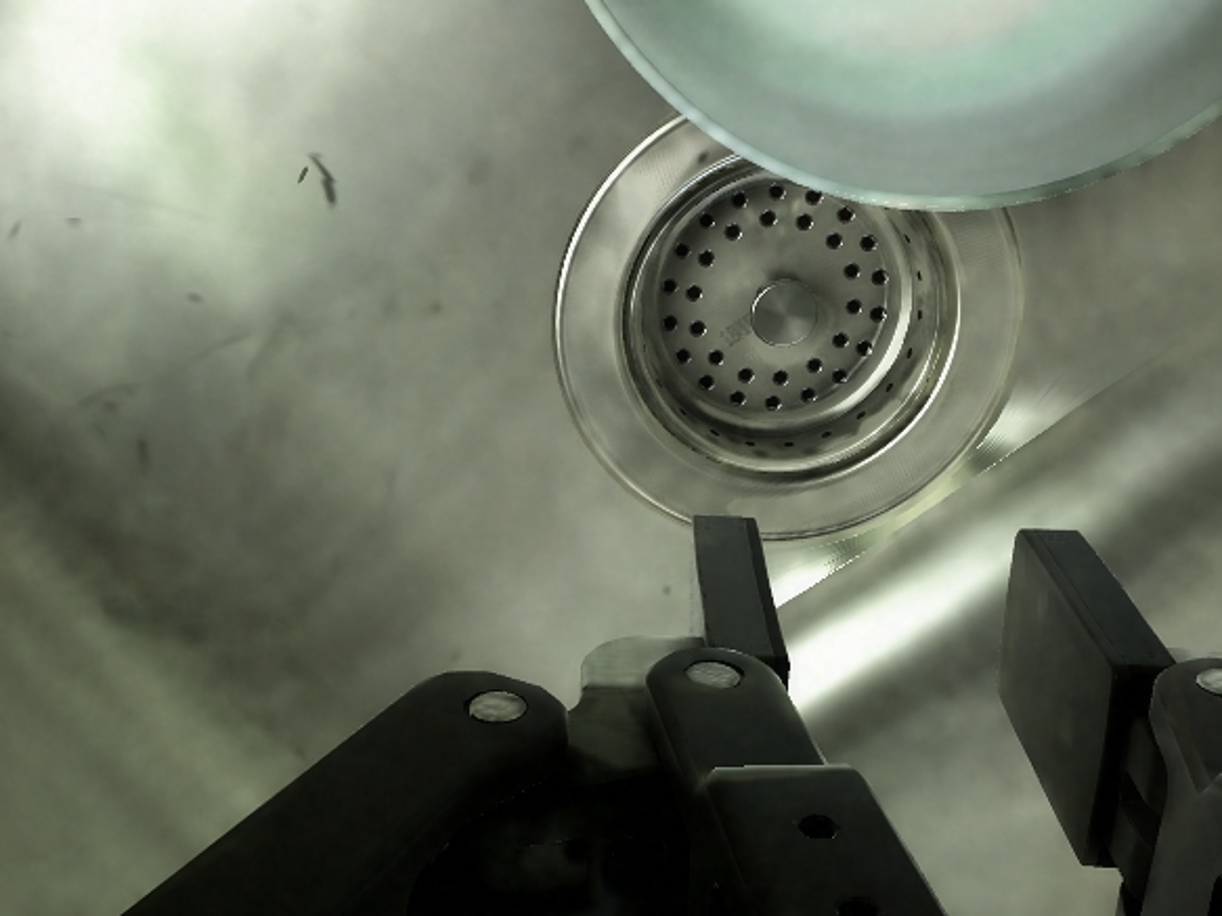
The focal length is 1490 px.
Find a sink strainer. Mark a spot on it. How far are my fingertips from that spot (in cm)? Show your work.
Where the fingertips would meet: pixel (873, 602), depth ≈ 17.3 cm
Sink strainer: pixel (791, 275), depth ≈ 40.0 cm
Forward = object depth − fingertip depth = 40.0 − 17.3 = 22.7 cm
Right of the fingertips ≈ 1.3 cm
Down from the fingertips ≈ -7.7 cm
Distance = √(forward² + right² + down²) = √(22.7² + 1.3² + (-7.7)²) = 24.0 cm
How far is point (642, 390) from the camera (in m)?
0.385
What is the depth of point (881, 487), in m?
0.396
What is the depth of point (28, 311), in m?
0.356
